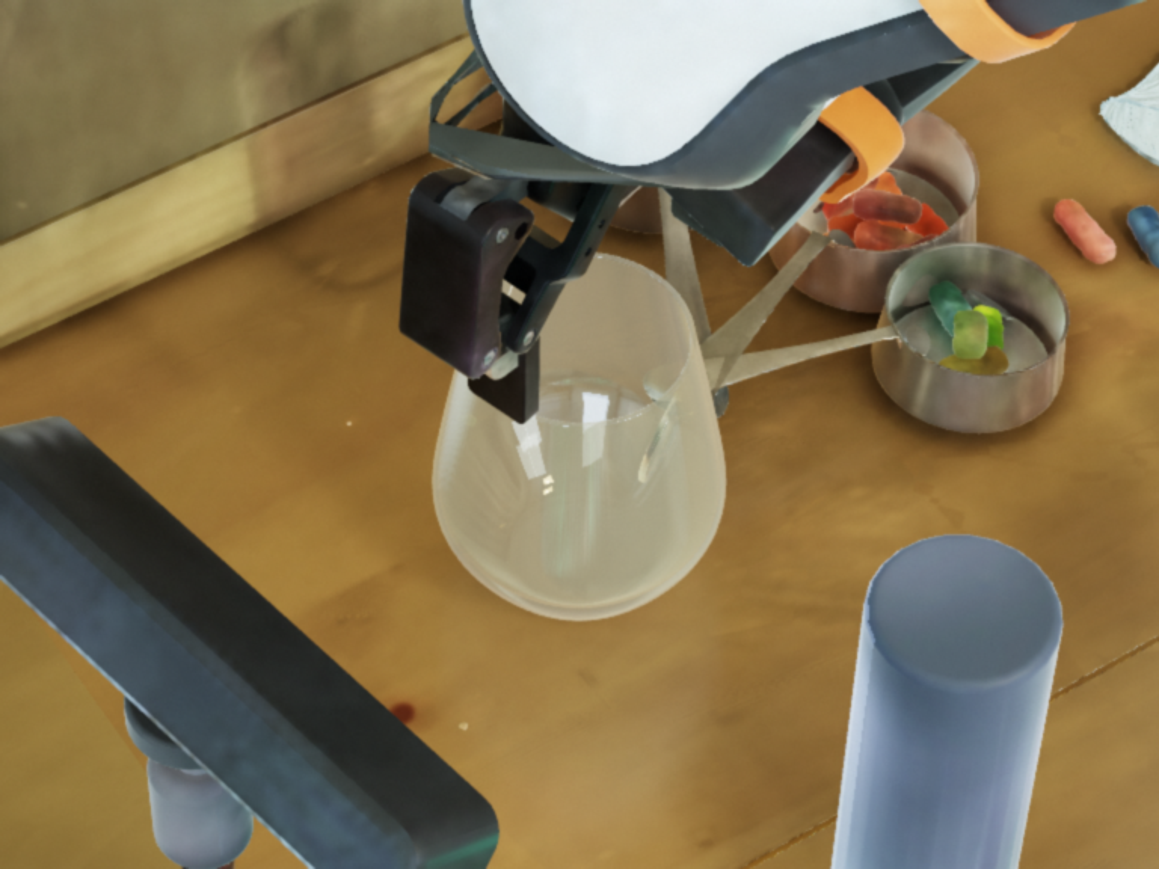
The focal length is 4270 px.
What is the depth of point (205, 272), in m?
1.442
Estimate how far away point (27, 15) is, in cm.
133.3
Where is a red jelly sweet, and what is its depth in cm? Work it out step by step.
Pixel: (873, 208)
Edge pixels: (852, 202), (921, 210)
Span in the image = √((921 - 852)² + (210 - 202)²) = 69 px
True span ≈ 2.3 cm
Depth = focal length × true span / span in the image = 4270 × 2.3 / 69 = 142.3 cm
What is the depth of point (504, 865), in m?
1.297
